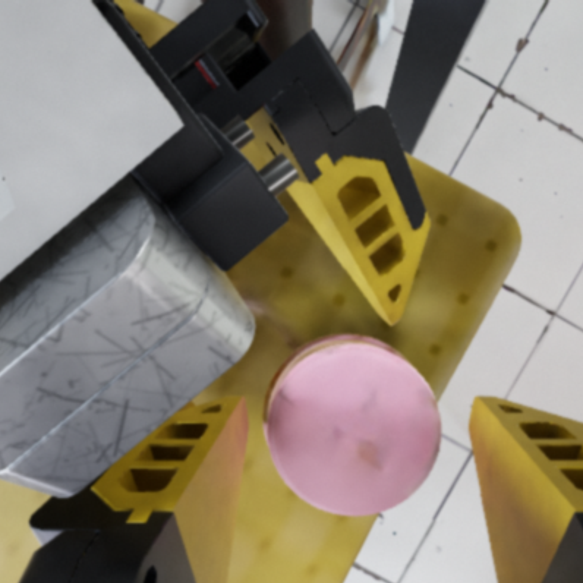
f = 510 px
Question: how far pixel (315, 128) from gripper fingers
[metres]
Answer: 0.080 m.

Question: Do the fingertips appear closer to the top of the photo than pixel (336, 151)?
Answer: No.

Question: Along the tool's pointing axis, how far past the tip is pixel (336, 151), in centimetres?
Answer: 1.4 cm.

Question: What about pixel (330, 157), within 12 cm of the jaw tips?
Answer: Yes.

